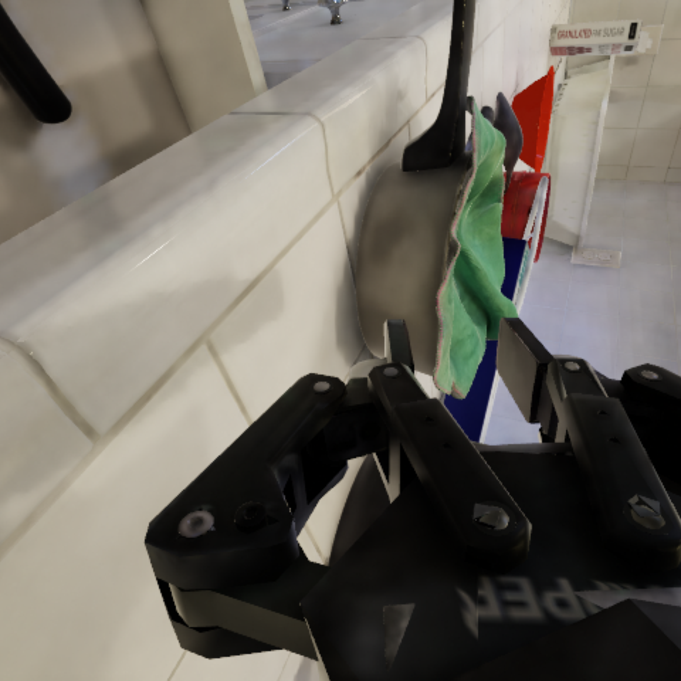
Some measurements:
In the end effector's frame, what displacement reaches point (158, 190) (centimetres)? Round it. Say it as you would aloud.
Left: ten centimetres; up: five centimetres; forward: two centimetres.
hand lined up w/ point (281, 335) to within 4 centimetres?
No.
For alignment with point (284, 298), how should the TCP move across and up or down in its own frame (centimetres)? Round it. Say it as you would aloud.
Left: seven centimetres; up: zero centimetres.
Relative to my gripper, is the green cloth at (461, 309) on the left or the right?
Right.
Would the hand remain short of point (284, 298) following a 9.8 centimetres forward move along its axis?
No.
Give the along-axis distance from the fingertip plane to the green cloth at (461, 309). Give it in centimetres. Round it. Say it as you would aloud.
Fifteen centimetres.
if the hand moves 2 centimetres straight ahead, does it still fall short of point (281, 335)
Yes.
